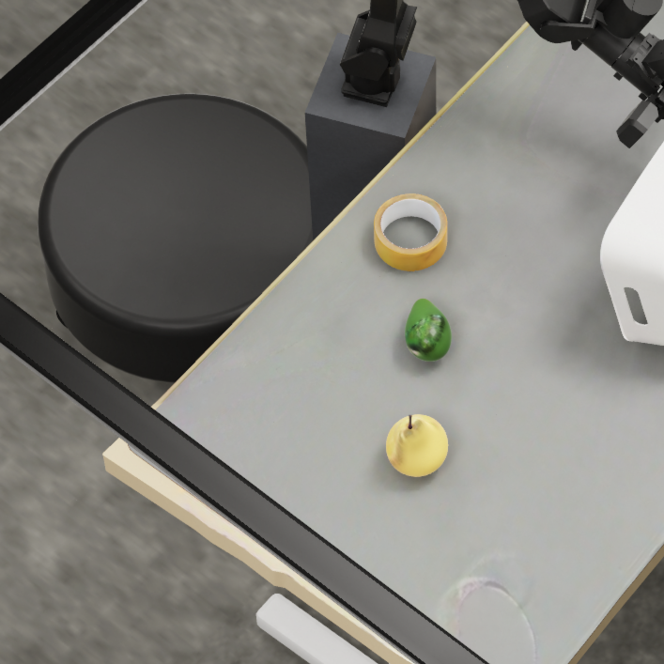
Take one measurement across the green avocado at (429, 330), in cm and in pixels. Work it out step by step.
Physical span ≈ 5.7 cm
Edge pixels: (405, 330), (450, 330)
Apparent span = 450 - 405 = 45 px
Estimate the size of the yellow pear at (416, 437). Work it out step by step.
Physical span ≈ 7.7 cm
Edge pixels: (416, 414), (416, 476)
Apparent span = 476 - 414 = 62 px
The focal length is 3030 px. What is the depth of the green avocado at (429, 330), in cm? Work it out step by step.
Depth = focal length × physical span / apparent span = 3030 × 5.7 / 45 = 383.8 cm
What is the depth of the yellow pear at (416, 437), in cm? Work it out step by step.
Depth = focal length × physical span / apparent span = 3030 × 7.7 / 62 = 376.3 cm
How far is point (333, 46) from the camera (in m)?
4.094
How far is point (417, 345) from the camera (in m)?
3.806
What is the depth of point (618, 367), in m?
3.848
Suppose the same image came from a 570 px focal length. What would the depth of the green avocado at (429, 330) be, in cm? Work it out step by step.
Depth = focal length × physical span / apparent span = 570 × 5.7 / 45 = 72.2 cm
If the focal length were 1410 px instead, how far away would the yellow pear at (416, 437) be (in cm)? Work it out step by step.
Depth = focal length × physical span / apparent span = 1410 × 7.7 / 62 = 175.1 cm
